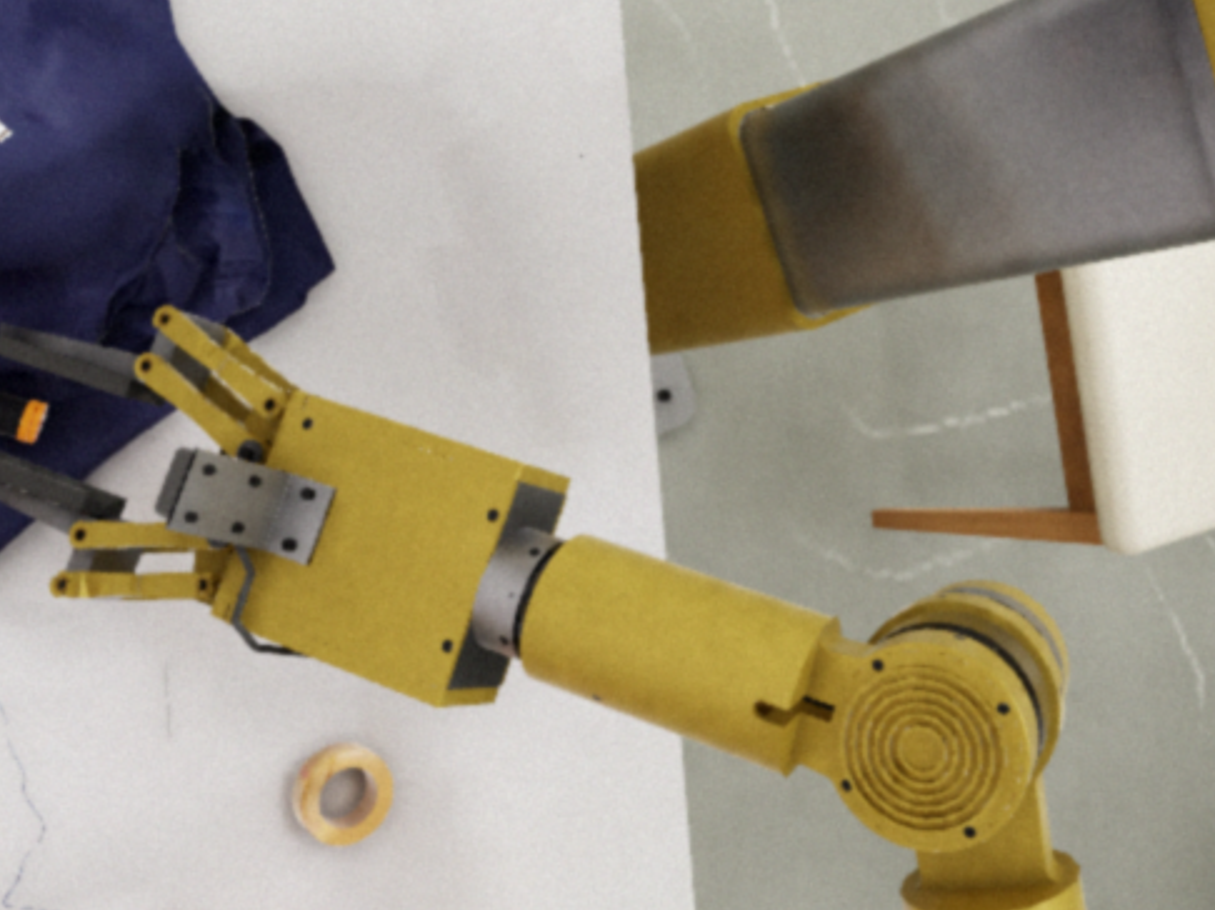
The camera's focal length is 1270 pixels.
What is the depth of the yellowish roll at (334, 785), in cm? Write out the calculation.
Actual size ≈ 4.7 cm
Endpoints: (307, 758), (377, 828)
Size in the image = √((377 − 307)² + (828 − 758)²) = 99 px
Distance from the camera = focal length × actual size / size in the image = 1270 × 4.7 / 99 = 60.3 cm
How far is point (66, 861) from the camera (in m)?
0.562
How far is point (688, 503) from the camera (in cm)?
165.9
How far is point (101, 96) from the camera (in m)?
0.547
